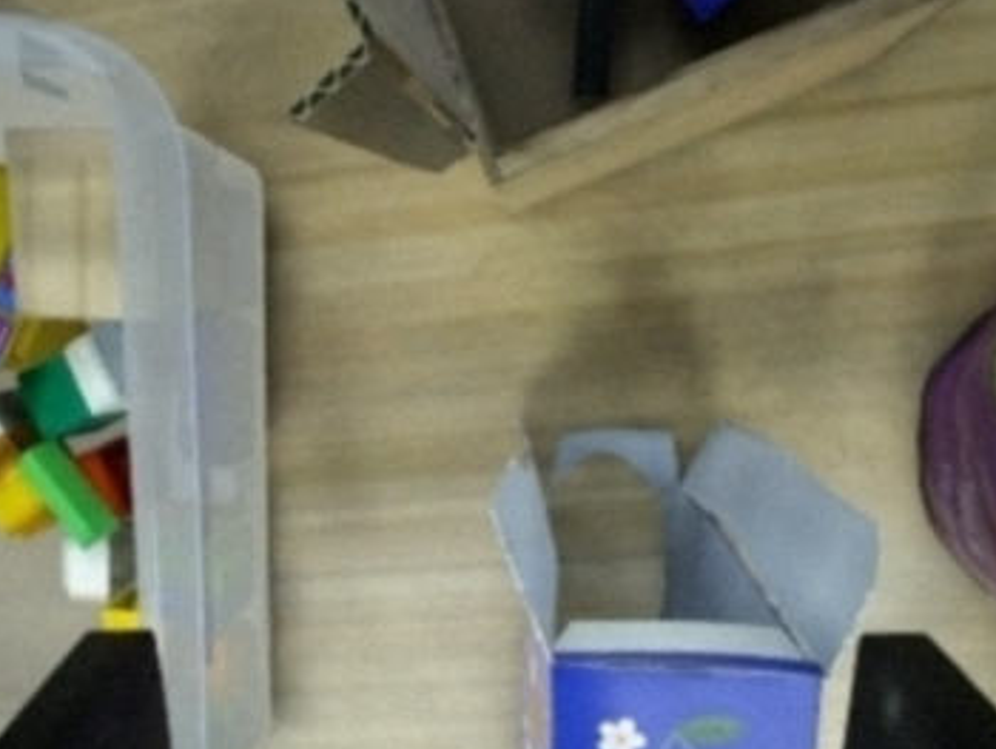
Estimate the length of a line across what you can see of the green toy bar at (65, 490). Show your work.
Actual size ≈ 5.1 cm
Endpoints: (31, 447), (105, 539)
Size in pixels = √((105 − 31)² + (539 − 447)²) = 118 px
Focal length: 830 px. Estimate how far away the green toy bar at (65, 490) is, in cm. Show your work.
Distance = focal length × actual size ÷ size in pixels = 830 × 5.1 ÷ 118 = 35.9 cm
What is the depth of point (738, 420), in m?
0.37
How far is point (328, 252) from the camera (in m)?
0.37
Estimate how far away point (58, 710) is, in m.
0.09
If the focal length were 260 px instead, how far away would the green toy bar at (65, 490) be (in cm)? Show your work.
Distance = focal length × actual size ÷ size in pixels = 260 × 5.1 ÷ 118 = 11.2 cm
